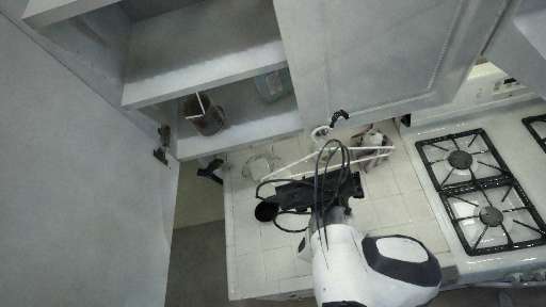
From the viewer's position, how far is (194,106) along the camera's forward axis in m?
0.771

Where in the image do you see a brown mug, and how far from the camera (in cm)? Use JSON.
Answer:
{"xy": [210, 116], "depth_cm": 72.7}

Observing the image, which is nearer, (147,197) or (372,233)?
(147,197)

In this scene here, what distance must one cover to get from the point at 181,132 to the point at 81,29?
349 millimetres

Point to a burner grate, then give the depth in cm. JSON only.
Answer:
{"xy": [532, 208], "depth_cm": 93.0}

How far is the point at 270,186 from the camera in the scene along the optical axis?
1194 mm

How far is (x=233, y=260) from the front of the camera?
108.2 centimetres

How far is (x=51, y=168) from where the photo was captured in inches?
16.19

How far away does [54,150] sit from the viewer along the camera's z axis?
421 mm

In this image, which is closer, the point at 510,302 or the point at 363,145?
the point at 363,145

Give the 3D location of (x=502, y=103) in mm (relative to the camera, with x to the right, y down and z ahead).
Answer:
(831, -179, 1013)

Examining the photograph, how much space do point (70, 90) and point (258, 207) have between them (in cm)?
78.0

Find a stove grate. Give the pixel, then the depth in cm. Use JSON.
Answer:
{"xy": [503, 176], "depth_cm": 100.7}

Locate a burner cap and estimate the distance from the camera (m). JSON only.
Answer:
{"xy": [462, 158], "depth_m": 1.077}

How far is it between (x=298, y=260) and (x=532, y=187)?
860 mm

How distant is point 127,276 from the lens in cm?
52.2

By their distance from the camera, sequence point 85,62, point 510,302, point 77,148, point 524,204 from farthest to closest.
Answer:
point 510,302, point 524,204, point 85,62, point 77,148

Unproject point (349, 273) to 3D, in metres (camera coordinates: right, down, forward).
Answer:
(0.099, 0.156, 0.364)

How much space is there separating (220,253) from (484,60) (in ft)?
6.146

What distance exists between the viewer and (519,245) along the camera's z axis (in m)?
0.896

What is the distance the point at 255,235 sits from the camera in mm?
1109

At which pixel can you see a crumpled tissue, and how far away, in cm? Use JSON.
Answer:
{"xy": [371, 141], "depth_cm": 99.0}
